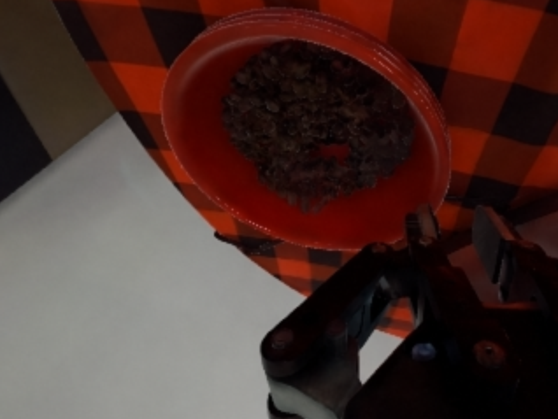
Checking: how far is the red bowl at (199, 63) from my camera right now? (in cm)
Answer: The depth is 16.6 centimetres.
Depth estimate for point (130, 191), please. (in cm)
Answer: That's 75.0 centimetres.
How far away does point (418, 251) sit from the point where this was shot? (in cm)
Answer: Roughly 10.8 centimetres from the viewpoint.
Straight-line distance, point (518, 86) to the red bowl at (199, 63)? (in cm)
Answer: Around 17.8 centimetres, point to point.
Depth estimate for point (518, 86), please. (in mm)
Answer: Around 159 millimetres.
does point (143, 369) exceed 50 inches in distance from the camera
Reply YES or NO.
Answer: NO
